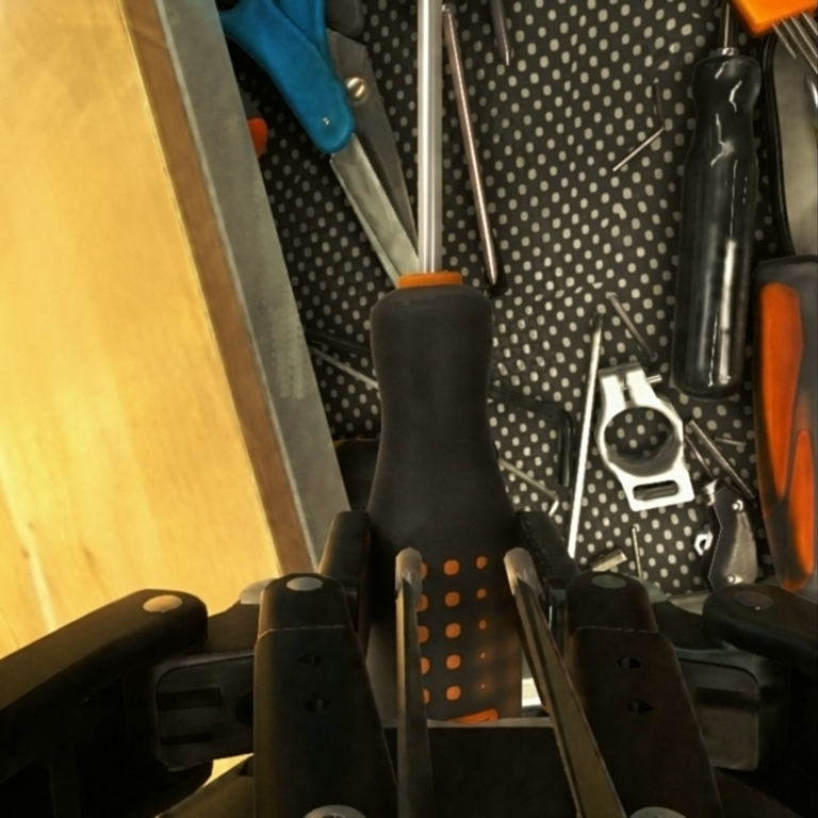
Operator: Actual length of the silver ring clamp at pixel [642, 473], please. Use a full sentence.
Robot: Measured along its longest side, the silver ring clamp at pixel [642, 473] is about 5.4 centimetres.
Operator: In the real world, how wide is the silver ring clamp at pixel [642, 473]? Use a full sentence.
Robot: The estimated width of the silver ring clamp at pixel [642, 473] is 3.0 centimetres.
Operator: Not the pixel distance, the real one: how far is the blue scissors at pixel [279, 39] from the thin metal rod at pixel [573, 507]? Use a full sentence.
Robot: The 3D distance between the blue scissors at pixel [279, 39] and the thin metal rod at pixel [573, 507] comes to 19.8 centimetres.
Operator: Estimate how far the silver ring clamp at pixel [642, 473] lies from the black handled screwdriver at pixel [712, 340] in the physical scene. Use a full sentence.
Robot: The direct distance between the black handled screwdriver at pixel [712, 340] and the silver ring clamp at pixel [642, 473] works out to 5.5 centimetres.
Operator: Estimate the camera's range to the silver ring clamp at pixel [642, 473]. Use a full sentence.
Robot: In this image, the depth of the silver ring clamp at pixel [642, 473] is roughly 30.6 centimetres.
